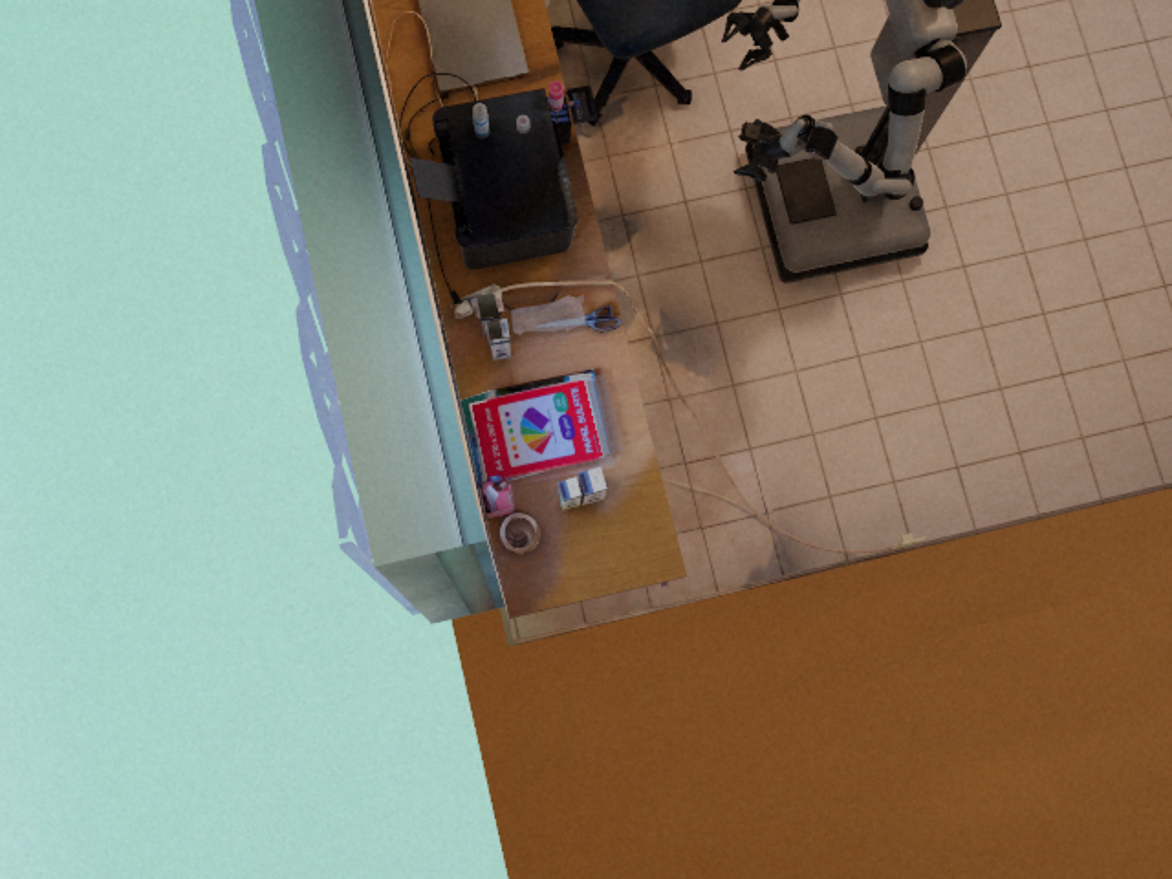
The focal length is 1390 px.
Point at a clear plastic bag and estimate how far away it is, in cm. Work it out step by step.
Position in the image: (568, 308)
Edge pixels: (512, 317), (584, 311)
Size in the image = sqrt((584 - 512)^2 + (317 - 311)^2) = 72 px
Actual size ≈ 18.3 cm
Distance = focal length * actual size / size in the image = 1390 * 18.3 / 72 = 353.3 cm
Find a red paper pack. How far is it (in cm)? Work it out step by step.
Position in the image: (528, 434)
Edge pixels: (478, 443), (614, 413)
Size in the image = sqrt((614 - 478)^2 + (443 - 413)^2) = 139 px
Actual size ≈ 35.4 cm
Distance = focal length * actual size / size in the image = 1390 * 35.4 / 139 = 354.0 cm
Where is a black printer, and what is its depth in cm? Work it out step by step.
Position in the image: (508, 207)
Edge pixels: (495, 97), (528, 259)
Size in the image = sqrt((528 - 495)^2 + (259 - 97)^2) = 165 px
Actual size ≈ 41.5 cm
Distance = focal length * actual size / size in the image = 1390 * 41.5 / 165 = 349.6 cm
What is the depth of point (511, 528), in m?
3.473
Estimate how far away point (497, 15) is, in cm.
373.6
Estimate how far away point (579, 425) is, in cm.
351.7
